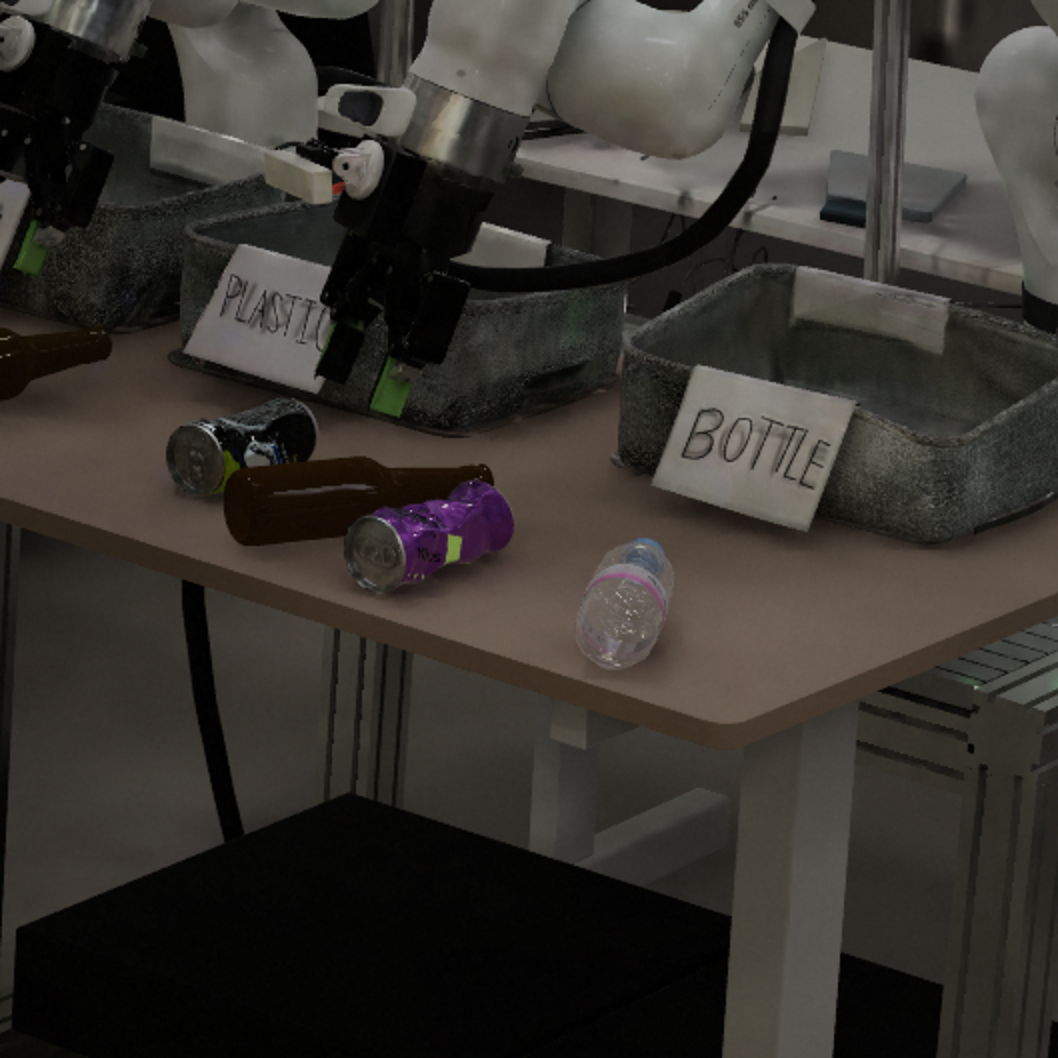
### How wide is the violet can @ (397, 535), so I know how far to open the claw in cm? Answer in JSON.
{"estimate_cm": 5}

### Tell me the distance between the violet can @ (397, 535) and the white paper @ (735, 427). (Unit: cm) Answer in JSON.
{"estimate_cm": 33}

